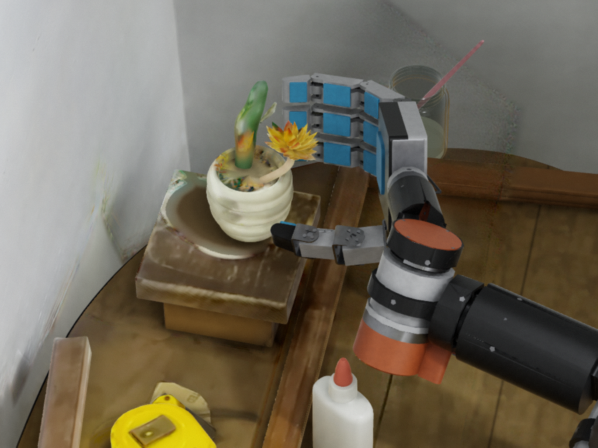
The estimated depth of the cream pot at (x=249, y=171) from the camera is 2.3 m.
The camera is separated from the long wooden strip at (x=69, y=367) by 2.3 m.
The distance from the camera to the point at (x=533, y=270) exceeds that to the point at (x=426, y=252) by 0.4 m.
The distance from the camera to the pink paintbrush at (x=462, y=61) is 2.5 m.
